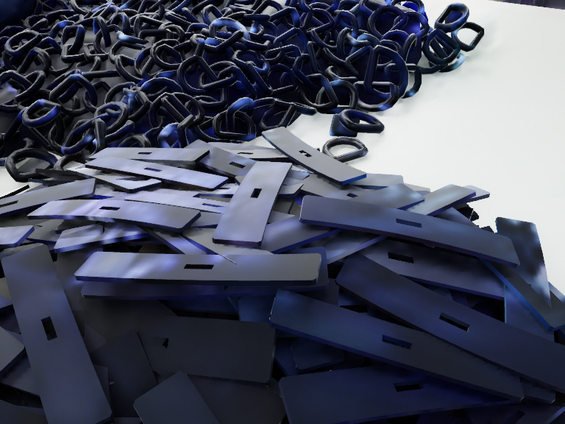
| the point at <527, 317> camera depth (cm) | 22.0 |
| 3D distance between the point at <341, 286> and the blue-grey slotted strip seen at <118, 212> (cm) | 10.8 |
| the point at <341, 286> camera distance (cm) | 21.6 |
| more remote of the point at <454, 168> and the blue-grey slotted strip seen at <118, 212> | point at <454, 168> |
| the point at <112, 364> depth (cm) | 20.4 |
